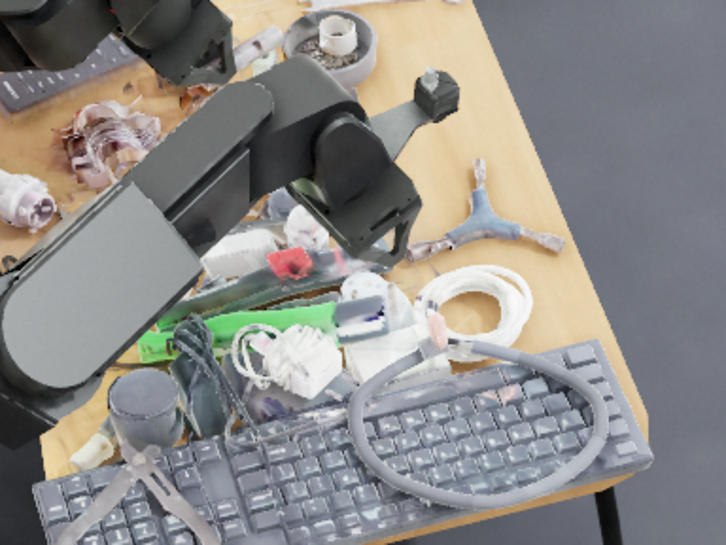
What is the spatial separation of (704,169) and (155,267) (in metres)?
0.895

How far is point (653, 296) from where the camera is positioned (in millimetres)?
3167

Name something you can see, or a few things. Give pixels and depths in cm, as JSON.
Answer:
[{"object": "plastic pipe fitting", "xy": [33, 212], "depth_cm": 292.5}, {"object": "riveted metal strips", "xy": [138, 462], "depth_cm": 272.1}, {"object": "white charger cable", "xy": [292, 368], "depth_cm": 274.6}, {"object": "curved strip", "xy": [82, 175], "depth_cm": 295.5}]

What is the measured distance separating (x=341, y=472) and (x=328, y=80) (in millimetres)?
288

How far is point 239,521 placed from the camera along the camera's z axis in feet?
8.807

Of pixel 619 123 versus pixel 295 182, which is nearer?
pixel 295 182

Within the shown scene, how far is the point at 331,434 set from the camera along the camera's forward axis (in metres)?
2.735

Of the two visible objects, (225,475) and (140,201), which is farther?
(225,475)

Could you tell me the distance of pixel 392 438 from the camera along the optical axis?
107.79 inches

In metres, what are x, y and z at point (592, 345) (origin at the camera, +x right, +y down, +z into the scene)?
(0.171, 0.054, 2.789)

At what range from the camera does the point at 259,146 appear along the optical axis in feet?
8.531

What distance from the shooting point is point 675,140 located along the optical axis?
129.55 inches

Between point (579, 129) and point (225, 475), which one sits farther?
point (579, 129)

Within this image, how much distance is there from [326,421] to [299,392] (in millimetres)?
30

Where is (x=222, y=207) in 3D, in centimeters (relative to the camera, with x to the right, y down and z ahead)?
(-9.7, -4.5, 258.3)

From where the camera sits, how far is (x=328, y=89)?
2631 millimetres

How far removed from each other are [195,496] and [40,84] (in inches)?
18.19

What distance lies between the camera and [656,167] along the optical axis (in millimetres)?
3270
